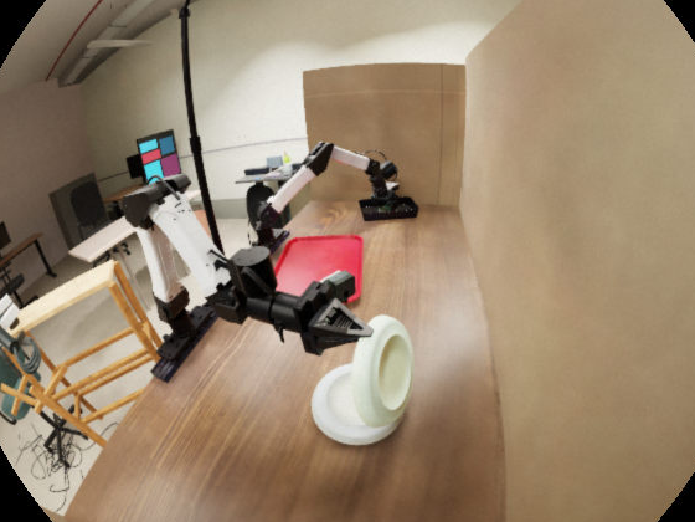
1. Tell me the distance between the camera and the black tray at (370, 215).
Roughly 120.9 centimeters
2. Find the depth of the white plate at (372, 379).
Roughly 34.6 centimeters
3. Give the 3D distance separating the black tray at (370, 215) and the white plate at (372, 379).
Roughly 93.7 centimeters
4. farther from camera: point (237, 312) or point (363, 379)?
Point (237, 312)
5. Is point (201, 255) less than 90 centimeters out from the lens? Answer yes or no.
Yes
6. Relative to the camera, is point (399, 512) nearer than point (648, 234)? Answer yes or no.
No
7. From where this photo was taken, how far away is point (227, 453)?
Roughly 40.4 centimeters
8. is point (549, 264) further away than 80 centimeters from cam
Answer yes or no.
No
